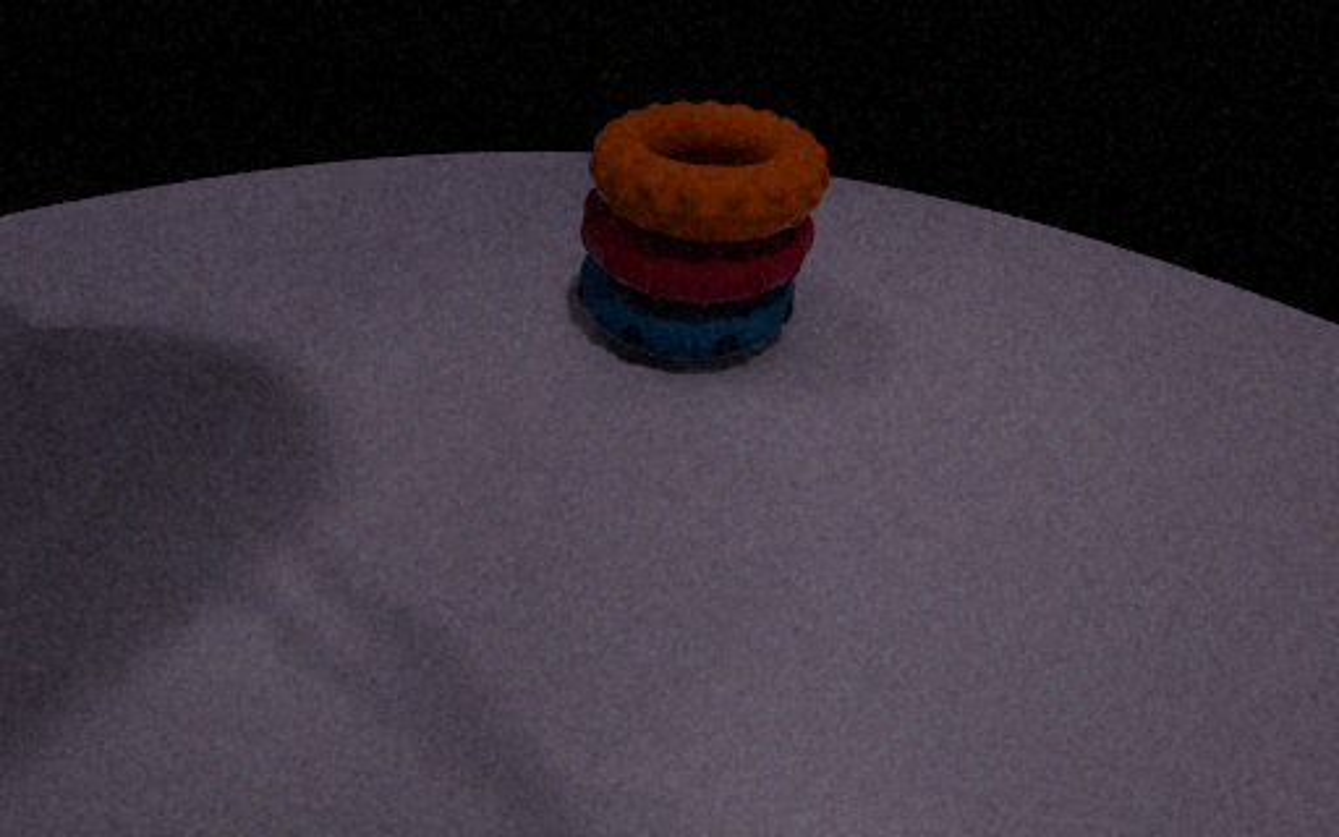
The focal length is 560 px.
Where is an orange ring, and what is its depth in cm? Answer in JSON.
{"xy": [728, 153], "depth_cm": 22.5}
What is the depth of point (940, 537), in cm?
17.3
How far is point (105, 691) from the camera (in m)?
0.132
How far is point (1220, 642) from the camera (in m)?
0.153
